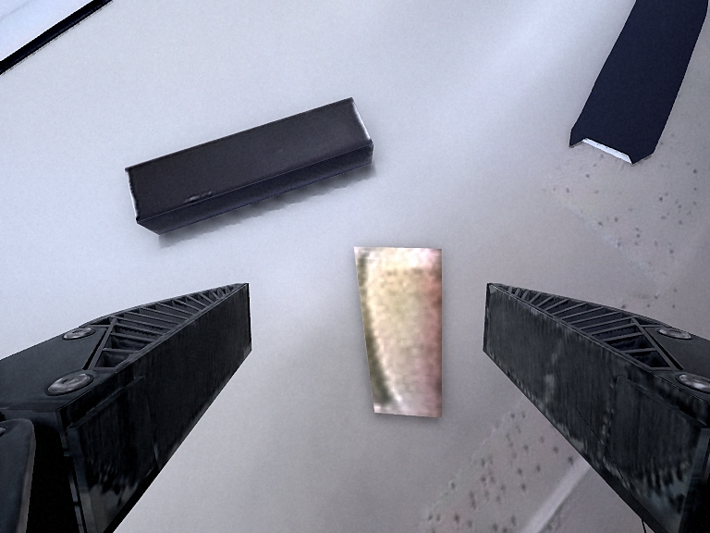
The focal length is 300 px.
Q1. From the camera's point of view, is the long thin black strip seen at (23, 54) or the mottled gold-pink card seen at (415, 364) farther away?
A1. The long thin black strip is further away.

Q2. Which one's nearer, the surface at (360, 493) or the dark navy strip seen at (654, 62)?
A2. Closer: the surface at (360, 493)

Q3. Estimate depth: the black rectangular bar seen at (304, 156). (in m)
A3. About 0.194 meters from the camera.

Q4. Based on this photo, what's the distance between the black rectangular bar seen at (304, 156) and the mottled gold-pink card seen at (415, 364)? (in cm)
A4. 14.8 centimeters

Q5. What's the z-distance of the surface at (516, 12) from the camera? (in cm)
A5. 25.3 centimeters.

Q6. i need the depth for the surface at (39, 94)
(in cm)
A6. I'd estimate 23.0 centimeters.

